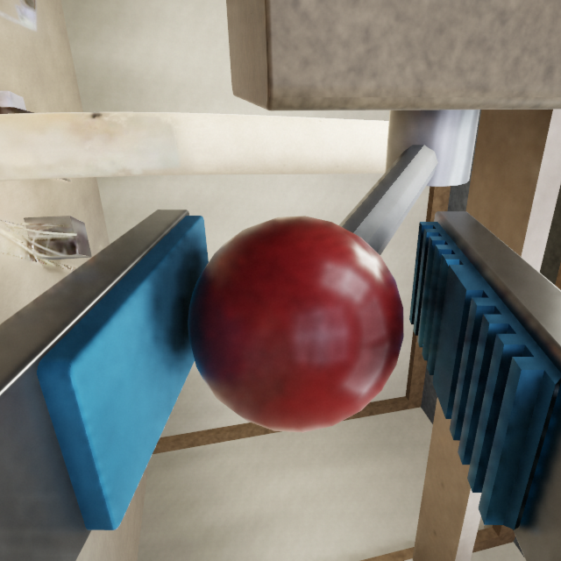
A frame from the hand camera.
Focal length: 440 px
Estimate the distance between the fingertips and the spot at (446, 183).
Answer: around 5.4 centimetres
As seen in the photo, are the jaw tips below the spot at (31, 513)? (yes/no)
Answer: no
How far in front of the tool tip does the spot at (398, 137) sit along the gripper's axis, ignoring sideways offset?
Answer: around 4.5 centimetres
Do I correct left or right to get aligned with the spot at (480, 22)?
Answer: right
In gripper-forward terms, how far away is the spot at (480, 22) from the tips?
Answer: around 1.8 centimetres
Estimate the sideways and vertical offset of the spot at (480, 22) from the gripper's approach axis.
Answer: right: 3.2 centimetres, up: 4.3 centimetres
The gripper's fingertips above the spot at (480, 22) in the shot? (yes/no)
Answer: no
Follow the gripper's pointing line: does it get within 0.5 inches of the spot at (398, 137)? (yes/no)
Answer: no
